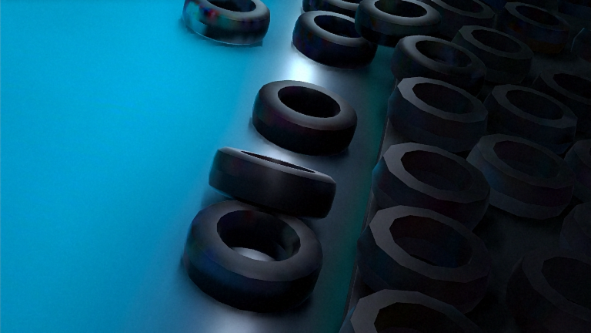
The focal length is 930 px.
What's the camera's distance to the loose ring @ (328,118) in millimetres?
Answer: 309
what is distance of the dark ring @ (527,190) to the camera
Report lengths in millimetres.
Answer: 273
From the dark ring @ (527,190), how far is the loose ring @ (328,118) in millimetres?
Answer: 71
Is the spot at (226,19) in front of the spot at (567,193), as seen from the camera? Answer yes or no.
Answer: no
Who is nearer to the camera, the spot at (435,31) or the spot at (467,263)?
Answer: spot at (467,263)
Give the 3D distance separating the spot at (462,101) and the spot at (368,294). Report lengths in millimetres.
Answer: 114
